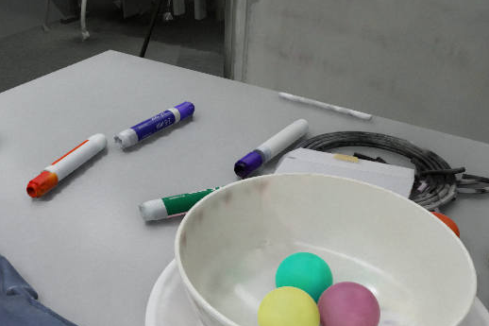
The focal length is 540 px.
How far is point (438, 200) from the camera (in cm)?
49.4
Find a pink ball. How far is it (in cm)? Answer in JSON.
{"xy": [344, 304], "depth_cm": 33.2}
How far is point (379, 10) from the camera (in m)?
1.135
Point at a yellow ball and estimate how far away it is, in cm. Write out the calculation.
Location: (293, 316)
Edges: (259, 305), (319, 325)
Span in the image = sqrt((319 - 259)^2 + (325 - 305)^2) = 63 px
Physical span ≈ 3.8 cm
Depth = focal length * physical span / span in the image = 540 * 3.8 / 63 = 32.6 cm
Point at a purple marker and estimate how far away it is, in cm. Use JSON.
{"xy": [122, 138], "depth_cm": 59.2}
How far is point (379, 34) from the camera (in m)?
1.158
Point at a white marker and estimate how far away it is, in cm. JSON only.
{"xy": [297, 128], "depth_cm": 60.2}
